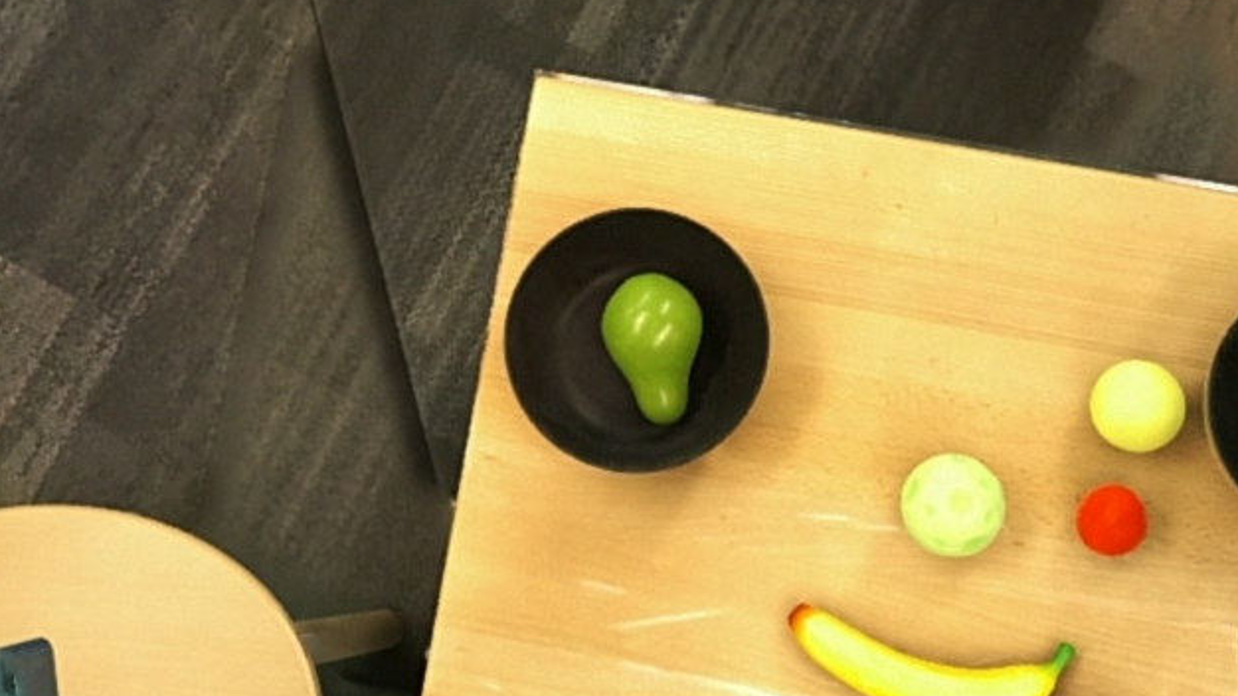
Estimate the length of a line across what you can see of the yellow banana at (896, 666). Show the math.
True size ≈ 15.3 cm
Opposite edges: (809, 653), (1049, 690)
Size in pixels = √((1049 - 809)² + (690 - 653)²) = 243 px
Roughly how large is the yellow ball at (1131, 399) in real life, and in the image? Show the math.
True size ≈ 5.7 cm
Opposite edges: (1105, 373), (1170, 438)
Size in pixels = √((1170 - 1105)² + (438 - 373)²) = 92 px
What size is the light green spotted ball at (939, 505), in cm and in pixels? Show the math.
True size ≈ 6.4 cm
Opposite edges: (902, 505), (1004, 505)
Size in pixels = 1004 - 902 = 102 px
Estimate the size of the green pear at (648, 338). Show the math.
True size ≈ 8.2 cm
Opposite edges: (636, 397), (662, 274)
Size in pixels = √((662 - 636)² + (397 - 274)²) = 126 px
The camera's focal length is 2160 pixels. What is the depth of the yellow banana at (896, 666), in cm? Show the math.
Distance = focal length · true size / size in pixels = 2160 · 15.3 / 243 = 136.0 cm
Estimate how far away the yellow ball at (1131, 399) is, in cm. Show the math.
Distance = focal length · true size / size in pixels = 2160 · 5.7 / 92 = 133.8 cm
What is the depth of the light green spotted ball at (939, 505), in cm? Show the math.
Distance = focal length · true size / size in pixels = 2160 · 6.4 / 102 = 135.5 cm
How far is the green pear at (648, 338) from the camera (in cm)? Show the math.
Distance = focal length · true size / size in pixels = 2160 · 8.2 / 126 = 140.6 cm
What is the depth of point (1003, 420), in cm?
142.8
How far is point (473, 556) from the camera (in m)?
1.42
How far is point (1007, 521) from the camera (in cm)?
141.5
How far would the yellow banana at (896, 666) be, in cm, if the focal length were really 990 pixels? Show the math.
Distance = focal length · true size / size in pixels = 990 · 15.3 / 243 = 62.3 cm
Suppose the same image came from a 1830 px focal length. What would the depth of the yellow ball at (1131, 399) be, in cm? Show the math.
Distance = focal length · true size / size in pixels = 1830 · 5.7 / 92 = 113.4 cm
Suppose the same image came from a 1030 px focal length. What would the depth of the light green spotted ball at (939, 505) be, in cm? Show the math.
Distance = focal length · true size / size in pixels = 1030 · 6.4 / 102 = 64.6 cm
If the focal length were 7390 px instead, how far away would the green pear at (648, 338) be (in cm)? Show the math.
Distance = focal length · true size / size in pixels = 7390 · 8.2 / 126 = 480.9 cm
